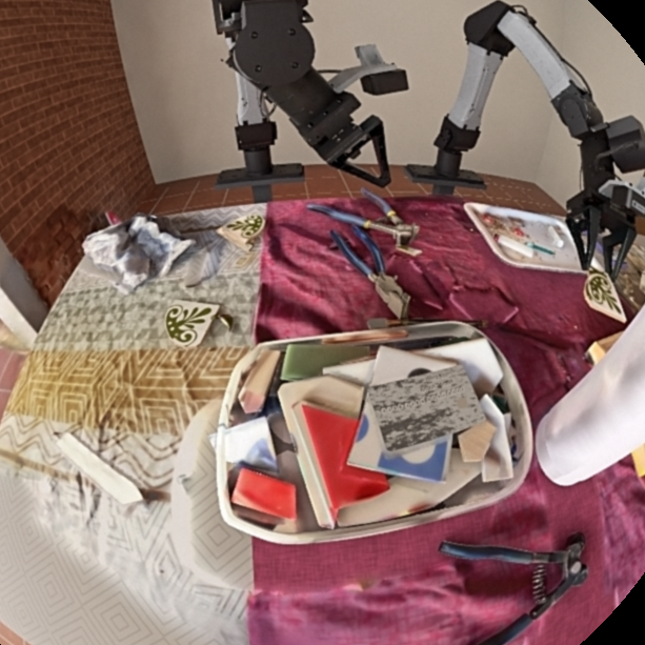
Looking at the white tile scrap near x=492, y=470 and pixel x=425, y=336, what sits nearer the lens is the white tile scrap near x=492, y=470.
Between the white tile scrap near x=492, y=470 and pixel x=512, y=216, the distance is 0.539 metres.
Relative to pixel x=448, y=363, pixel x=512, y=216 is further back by 0.284 metres.
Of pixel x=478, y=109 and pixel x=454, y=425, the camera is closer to pixel x=454, y=425.
